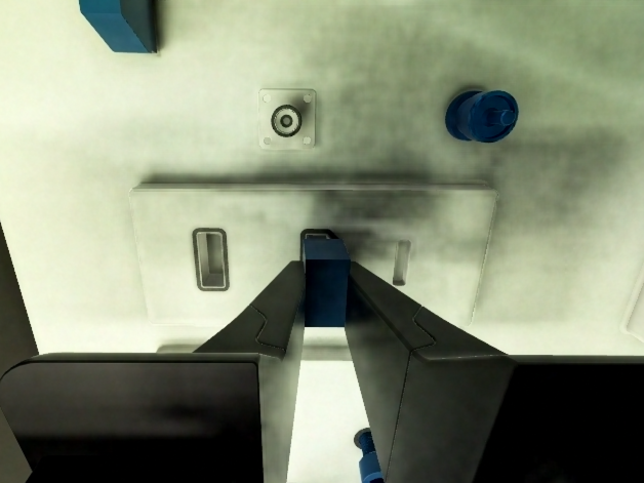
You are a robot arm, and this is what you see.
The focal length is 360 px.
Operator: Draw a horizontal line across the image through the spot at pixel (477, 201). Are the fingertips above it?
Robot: no
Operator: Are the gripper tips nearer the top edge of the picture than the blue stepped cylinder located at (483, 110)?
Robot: no
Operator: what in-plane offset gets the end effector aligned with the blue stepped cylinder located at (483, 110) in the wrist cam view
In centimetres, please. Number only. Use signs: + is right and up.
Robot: [4.5, 4.8]
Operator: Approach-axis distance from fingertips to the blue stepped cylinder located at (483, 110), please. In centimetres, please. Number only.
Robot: 0.9
